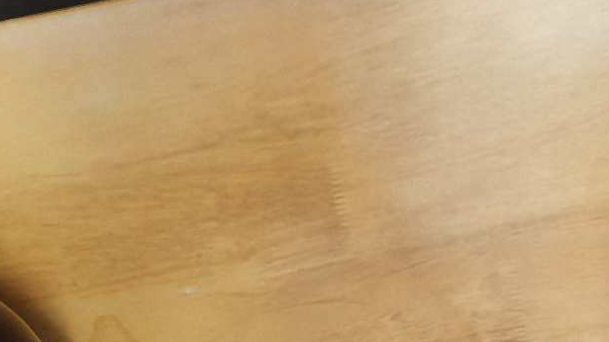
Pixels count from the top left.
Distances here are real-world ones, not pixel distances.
Judging from the image, how far is the spot at 437,216 from the spot at 582,185?
7.3 cm.
Is the separation between the spot at 582,185 and the camera under 60 cm? Yes or no?
Yes.
Checking: how far is the spot at 333,255 from my camera right now?
37.1 cm.
